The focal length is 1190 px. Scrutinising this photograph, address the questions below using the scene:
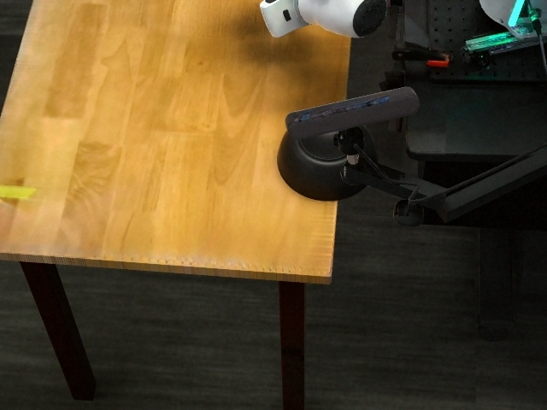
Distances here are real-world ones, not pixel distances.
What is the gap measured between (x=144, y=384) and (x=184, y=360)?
0.101 m

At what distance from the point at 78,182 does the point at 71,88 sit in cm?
20.5

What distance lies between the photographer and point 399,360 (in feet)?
8.594

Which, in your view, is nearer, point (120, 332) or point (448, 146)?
point (448, 146)

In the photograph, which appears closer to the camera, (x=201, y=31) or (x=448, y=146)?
(x=448, y=146)

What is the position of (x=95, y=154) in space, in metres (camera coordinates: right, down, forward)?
(-0.305, -0.087, 2.043)

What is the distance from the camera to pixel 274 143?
2047 mm

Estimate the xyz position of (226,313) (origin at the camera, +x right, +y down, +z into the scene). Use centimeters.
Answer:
(-10.7, 24.4, 269.2)

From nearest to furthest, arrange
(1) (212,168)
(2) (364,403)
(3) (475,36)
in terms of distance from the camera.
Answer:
(1) (212,168) → (3) (475,36) → (2) (364,403)

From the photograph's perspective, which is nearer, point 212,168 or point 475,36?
point 212,168

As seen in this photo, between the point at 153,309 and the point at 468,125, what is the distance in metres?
0.950

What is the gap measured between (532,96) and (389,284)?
74.4cm

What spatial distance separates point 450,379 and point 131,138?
960mm

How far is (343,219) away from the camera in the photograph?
282.3 cm

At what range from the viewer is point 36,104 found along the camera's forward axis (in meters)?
2.105

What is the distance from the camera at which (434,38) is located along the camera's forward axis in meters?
2.169

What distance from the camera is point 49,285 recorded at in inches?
84.74

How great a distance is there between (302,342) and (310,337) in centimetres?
41.6

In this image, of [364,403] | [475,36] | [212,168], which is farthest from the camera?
[364,403]

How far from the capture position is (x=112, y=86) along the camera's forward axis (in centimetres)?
212.4

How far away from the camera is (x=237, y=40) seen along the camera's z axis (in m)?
2.176

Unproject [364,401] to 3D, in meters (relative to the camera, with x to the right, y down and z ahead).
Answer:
(0.196, 0.423, 2.567)

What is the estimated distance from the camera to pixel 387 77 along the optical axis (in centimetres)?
216.9
